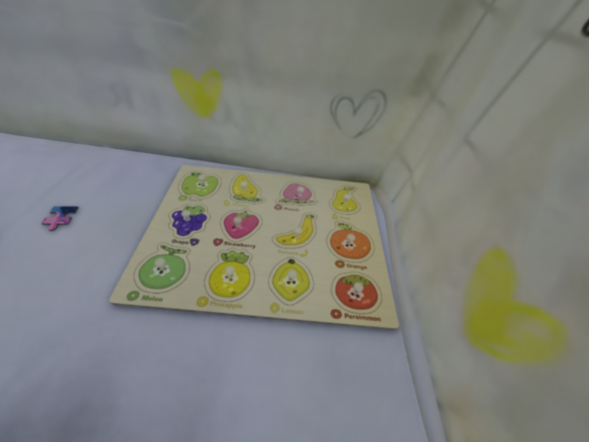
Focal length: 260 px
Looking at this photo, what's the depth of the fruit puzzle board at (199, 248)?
12.2 in
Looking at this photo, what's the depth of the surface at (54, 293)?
10.3 in
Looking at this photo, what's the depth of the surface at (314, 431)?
8.4 in
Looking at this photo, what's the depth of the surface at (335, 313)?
10.8 in
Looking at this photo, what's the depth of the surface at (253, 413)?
8.5 in
